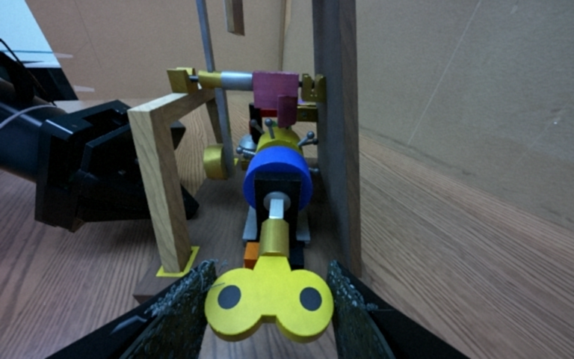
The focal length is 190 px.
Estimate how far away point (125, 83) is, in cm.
65.8
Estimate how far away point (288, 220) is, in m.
0.14
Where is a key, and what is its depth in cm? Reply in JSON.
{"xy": [312, 313], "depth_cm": 7.1}
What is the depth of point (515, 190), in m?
0.27
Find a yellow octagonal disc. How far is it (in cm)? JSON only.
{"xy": [212, 161], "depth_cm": 17.5}
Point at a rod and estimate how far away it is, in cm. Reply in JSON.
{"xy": [208, 77], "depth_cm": 14.4}
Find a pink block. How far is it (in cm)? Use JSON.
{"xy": [273, 93], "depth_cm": 15.0}
